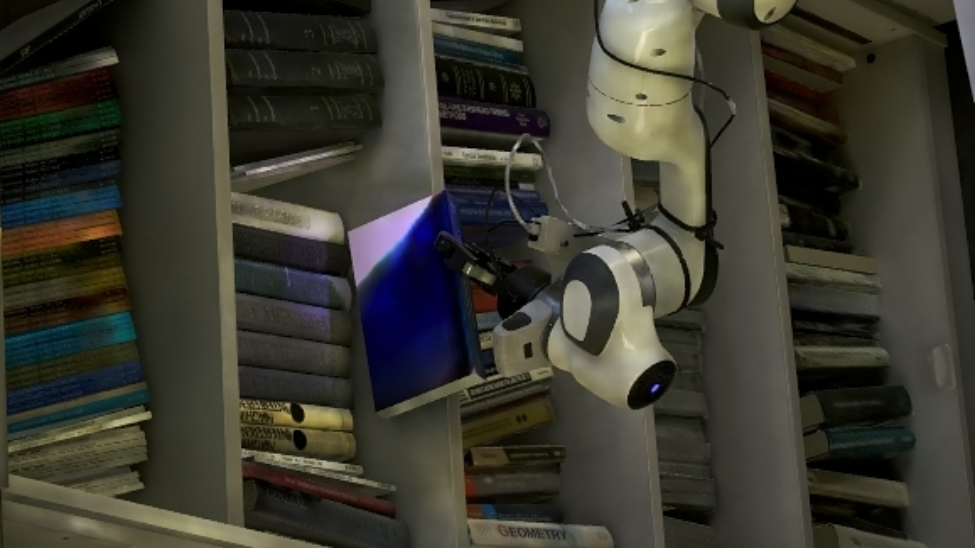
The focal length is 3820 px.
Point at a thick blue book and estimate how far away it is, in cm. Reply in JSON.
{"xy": [419, 353], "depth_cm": 433.2}
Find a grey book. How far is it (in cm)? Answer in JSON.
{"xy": [294, 327], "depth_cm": 437.7}
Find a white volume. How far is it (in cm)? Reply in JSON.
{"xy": [329, 226], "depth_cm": 448.4}
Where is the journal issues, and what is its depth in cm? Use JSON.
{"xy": [37, 295], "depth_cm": 404.3}
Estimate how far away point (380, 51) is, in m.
4.530
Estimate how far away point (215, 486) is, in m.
4.018
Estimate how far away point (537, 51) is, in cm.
489.1
